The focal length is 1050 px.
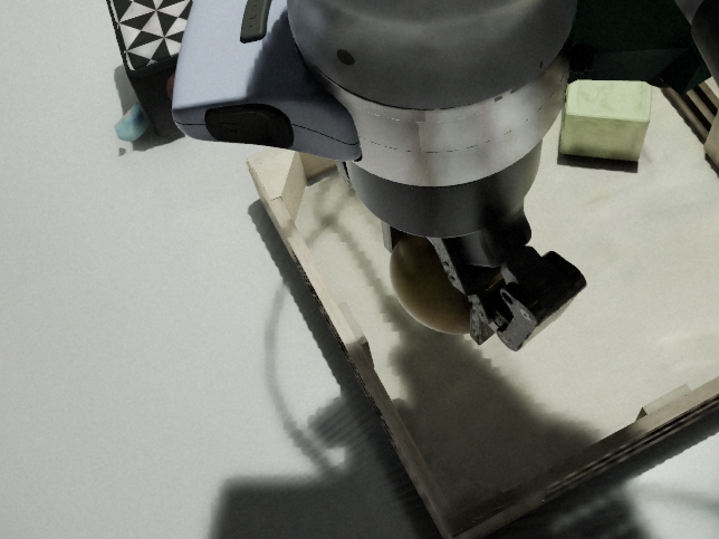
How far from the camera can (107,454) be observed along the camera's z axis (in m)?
0.669

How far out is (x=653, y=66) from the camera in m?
0.358

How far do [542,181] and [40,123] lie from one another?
36.9cm

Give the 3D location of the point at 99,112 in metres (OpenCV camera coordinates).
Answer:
(-0.192, -0.117, 0.776)

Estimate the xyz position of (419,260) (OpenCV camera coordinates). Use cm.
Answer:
(2.7, -0.4, 48.4)

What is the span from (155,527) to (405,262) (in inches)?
10.59

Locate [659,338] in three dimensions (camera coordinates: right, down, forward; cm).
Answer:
(18.8, 4.3, 66.1)

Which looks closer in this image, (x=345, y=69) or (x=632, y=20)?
(x=345, y=69)

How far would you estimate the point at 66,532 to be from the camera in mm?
651

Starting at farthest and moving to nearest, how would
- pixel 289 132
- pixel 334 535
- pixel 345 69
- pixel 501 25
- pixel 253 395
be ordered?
pixel 253 395
pixel 334 535
pixel 289 132
pixel 345 69
pixel 501 25

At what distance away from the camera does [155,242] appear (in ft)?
2.387

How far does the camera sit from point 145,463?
664mm

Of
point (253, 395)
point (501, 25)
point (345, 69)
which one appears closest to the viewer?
point (501, 25)

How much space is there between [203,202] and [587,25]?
42.2 cm

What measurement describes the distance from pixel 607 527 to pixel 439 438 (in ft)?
0.366

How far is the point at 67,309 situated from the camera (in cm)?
71.3

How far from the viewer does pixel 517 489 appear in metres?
0.585

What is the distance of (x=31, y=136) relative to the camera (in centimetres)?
77.3

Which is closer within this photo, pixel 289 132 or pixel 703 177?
pixel 289 132

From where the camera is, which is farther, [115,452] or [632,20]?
[115,452]

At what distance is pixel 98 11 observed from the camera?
0.815 m

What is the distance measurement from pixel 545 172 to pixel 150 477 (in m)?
0.329

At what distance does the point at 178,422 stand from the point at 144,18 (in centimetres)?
26.9
